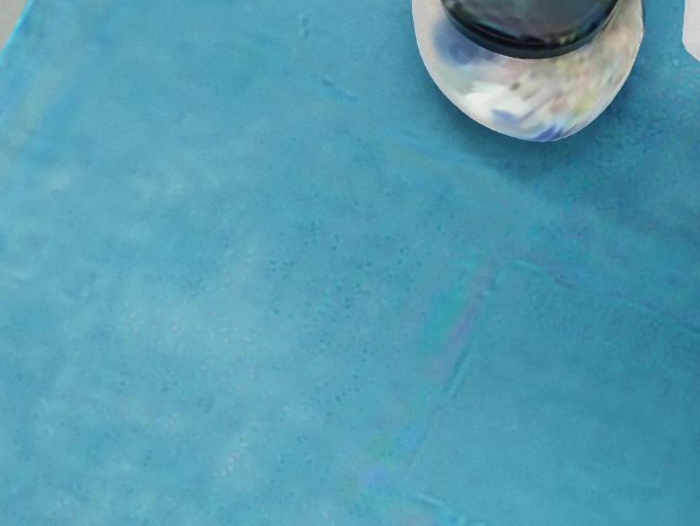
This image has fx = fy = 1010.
### What's the camera depth reading for the surface at [611, 60]? (in inches)
Maybe 15 in.

### what is distance of the surface at [527, 86] to the camera
(in inches)
Around 15 in.

### Is the separation between the surface at [463, 2] and the camera under 6 in?
nope

### how far between the surface at [558, 18] and the surface at [603, 29]
(in inches)
Looks like 1 in.

